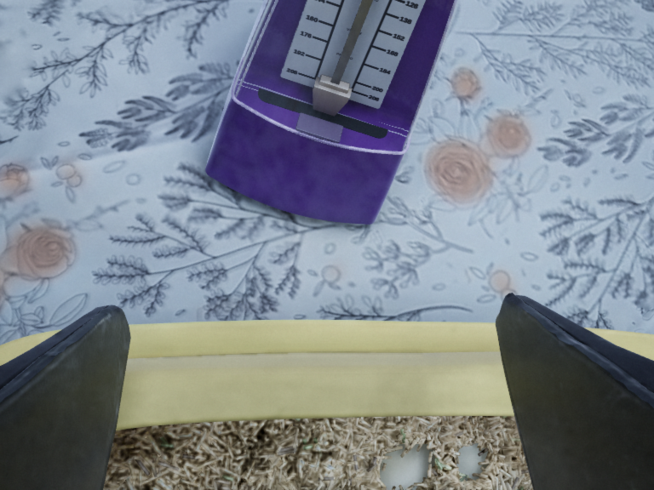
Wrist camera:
Query: How far are the purple metronome at (274,150) and point (490,478) from each other? Measure in mm.
Result: approx. 188 mm
Query: Say which is nearer to the lens: point (645,219) or the purple metronome at (274,150).
Result: the purple metronome at (274,150)
Query: How far does point (463,446) sit from point (368,235)? Measure in mm.
Result: approx. 117 mm
Query: Can you tell how far point (490,478) is from the camera? Measure in mm.
Result: approx. 320 mm
Query: Please determine how far apart point (645,219) and point (135,56) are. Measure in mm.
Result: approx. 306 mm
Query: What is the distance between the camera and point (463,446)? Measure in mm.
Result: approx. 323 mm
